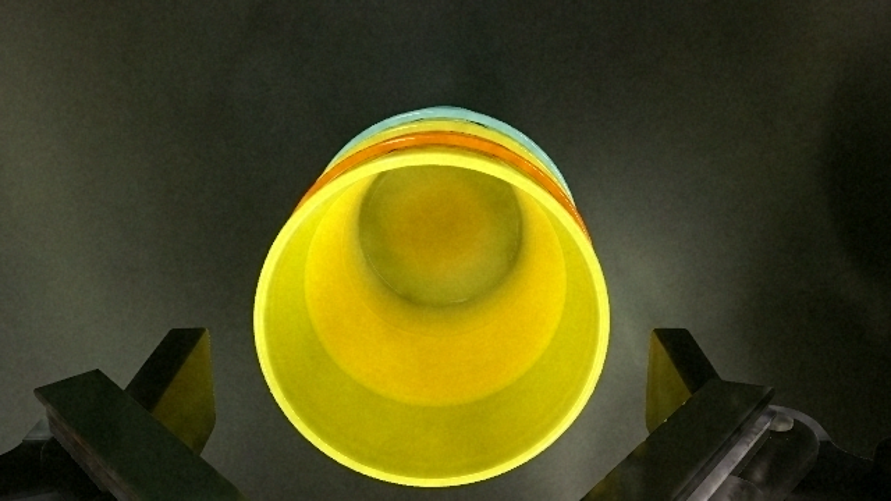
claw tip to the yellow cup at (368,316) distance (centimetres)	7.1
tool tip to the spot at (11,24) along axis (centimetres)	15.4
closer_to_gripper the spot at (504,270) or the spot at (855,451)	spot at (504,270)
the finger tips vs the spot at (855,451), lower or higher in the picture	higher
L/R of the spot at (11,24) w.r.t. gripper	left
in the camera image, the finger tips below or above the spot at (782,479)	above
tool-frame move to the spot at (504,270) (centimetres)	right: 2.1 / down: 1.2 / forward: 8.7
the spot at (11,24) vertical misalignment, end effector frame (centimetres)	up: 5.8
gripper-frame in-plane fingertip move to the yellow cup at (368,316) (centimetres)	left: 1.9 / down: 1.9
